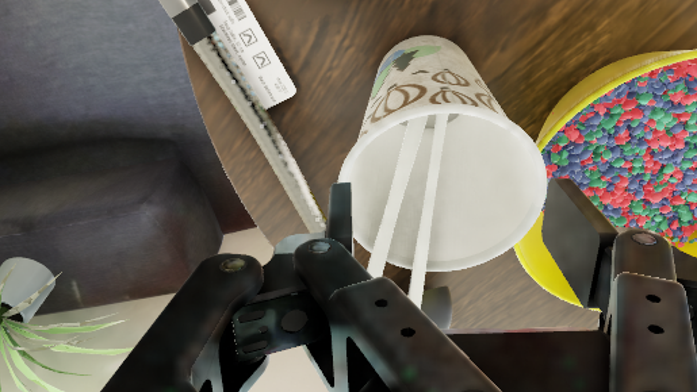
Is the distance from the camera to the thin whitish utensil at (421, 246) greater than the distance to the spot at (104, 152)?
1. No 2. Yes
1.
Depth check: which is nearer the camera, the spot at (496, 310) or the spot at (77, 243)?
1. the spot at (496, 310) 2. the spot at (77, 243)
1.
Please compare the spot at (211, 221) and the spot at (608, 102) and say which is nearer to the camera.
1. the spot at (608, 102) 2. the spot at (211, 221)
1.
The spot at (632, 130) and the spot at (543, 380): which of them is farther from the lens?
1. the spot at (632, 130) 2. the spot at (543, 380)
1.
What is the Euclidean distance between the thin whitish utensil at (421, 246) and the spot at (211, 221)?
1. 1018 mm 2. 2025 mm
1.
